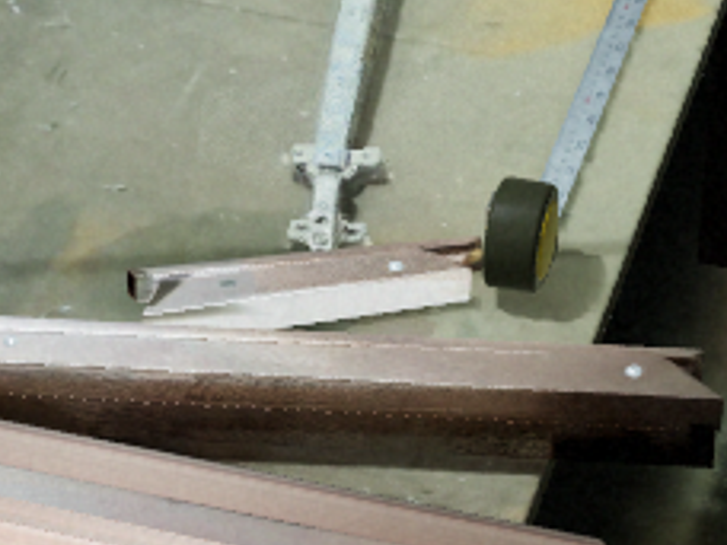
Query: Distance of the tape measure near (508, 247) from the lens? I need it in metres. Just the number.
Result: 2.88
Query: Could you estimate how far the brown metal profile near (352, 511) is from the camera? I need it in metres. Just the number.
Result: 2.74
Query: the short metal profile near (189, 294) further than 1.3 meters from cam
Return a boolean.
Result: True
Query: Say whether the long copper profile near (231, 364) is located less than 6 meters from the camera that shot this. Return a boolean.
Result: True
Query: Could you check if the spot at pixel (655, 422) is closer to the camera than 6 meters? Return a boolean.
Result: True
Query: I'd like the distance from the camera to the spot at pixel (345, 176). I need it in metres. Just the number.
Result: 2.98
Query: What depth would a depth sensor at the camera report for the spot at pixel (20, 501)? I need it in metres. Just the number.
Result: 2.72
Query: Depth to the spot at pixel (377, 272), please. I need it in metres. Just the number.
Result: 2.90
